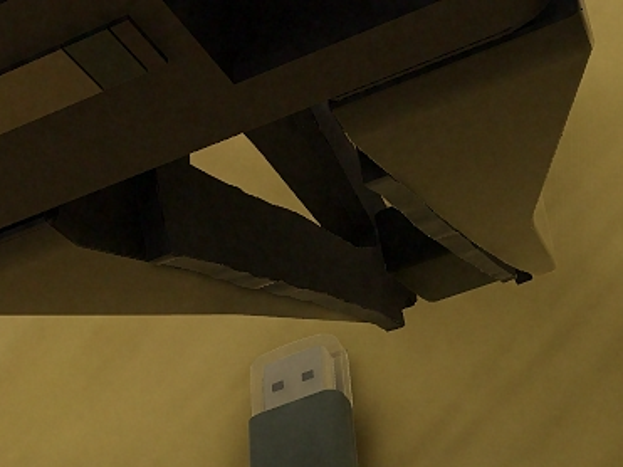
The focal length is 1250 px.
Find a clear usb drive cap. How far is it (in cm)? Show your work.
Pixel: (267, 380)
Opposite edges: (250, 379), (348, 367)
Apparent size = sqrt((348 - 250)**2 + (379 - 367)**2) = 99 px
Real size ~ 1.8 cm
Distance = focal length * real size / apparent size = 1250 * 1.8 / 99 = 22.7 cm
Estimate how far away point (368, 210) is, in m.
0.169
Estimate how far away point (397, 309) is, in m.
0.167
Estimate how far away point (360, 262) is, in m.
0.159
